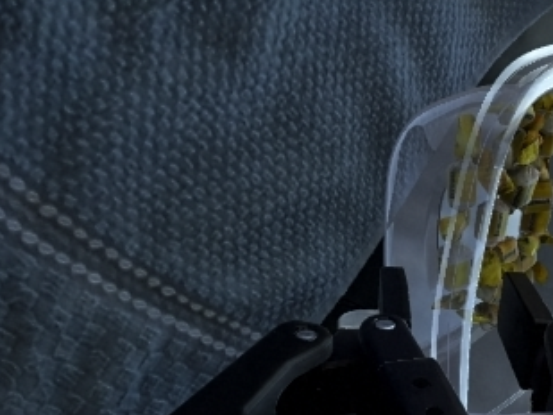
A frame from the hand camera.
Q: Depth estimate for the sweet @ x=541, y=190, please.
A: 24.6 cm
Q: So how far away from us is the surface at x=17, y=276 in this picture?
A: 12.7 cm
Q: Find the real distance, not the image one, between the sweet @ x=541, y=190 and the surface at x=38, y=101.
A: 23.3 cm
Q: For the surface at x=448, y=81 and the surface at x=131, y=217, how much farther from the camera is the first?
A: 6.3 cm
Q: Estimate how far from the lens the surface at x=296, y=199 is.
A: 17.3 cm
Q: How much distance separates the camera from the surface at x=38, y=101?
A: 12.3 cm
Q: Estimate how far from the lens the surface at x=102, y=111 is.
A: 13.2 cm
